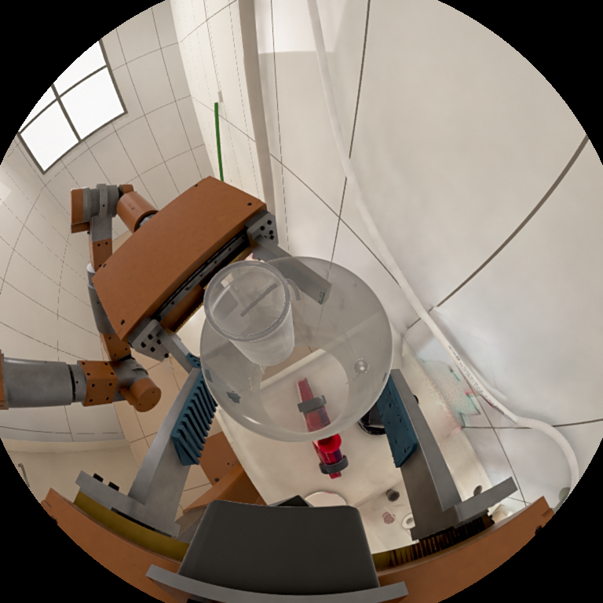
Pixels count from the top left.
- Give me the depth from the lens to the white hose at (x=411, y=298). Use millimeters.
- about 352 mm
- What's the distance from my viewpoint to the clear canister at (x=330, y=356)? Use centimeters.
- about 8.9 cm
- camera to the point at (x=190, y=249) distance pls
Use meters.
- about 0.156 m
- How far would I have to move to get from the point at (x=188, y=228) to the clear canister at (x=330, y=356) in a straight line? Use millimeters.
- about 154 mm
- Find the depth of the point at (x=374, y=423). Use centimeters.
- about 39.0 cm
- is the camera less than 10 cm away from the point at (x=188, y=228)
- no
